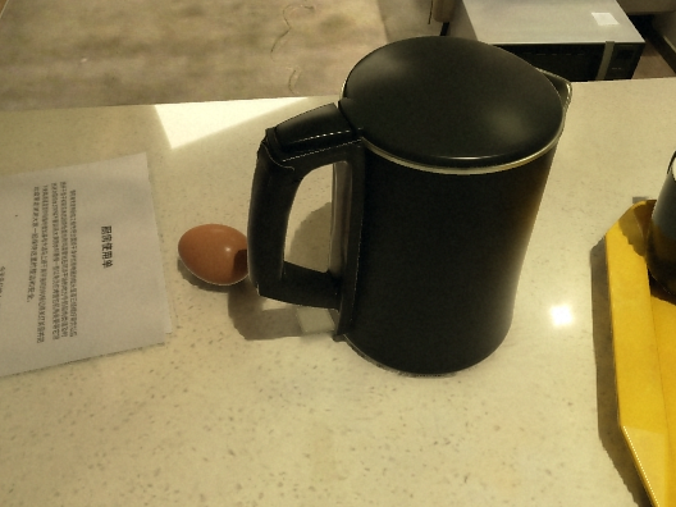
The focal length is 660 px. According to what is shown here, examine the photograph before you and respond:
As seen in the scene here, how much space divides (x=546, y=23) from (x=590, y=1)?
22.1 cm

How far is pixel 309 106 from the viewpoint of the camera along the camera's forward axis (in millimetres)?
663

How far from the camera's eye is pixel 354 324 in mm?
449

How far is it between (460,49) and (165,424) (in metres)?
0.297

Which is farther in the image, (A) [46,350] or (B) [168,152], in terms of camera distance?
(B) [168,152]

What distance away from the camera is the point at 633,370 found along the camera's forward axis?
1.383 feet

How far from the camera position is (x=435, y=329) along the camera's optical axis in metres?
0.416

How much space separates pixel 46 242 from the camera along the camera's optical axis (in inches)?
20.87

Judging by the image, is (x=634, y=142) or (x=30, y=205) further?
(x=634, y=142)

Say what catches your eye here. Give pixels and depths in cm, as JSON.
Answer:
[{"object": "brown egg", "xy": [222, 260], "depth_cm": 47.5}, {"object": "black kettle", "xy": [412, 106], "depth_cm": 34.4}, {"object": "white printed paper", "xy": [4, 275], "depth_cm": 50.7}]

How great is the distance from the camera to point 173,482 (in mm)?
402

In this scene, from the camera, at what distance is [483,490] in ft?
1.306

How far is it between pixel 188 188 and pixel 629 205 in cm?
38.5

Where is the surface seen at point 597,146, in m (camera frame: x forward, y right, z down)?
(0.623, 0.248, -0.102)

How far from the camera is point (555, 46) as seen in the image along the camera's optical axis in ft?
6.044

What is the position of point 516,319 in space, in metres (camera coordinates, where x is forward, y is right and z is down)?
(0.485, 0.132, 0.049)

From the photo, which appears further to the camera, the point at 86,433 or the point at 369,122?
the point at 86,433

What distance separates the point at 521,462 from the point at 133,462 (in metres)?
0.242
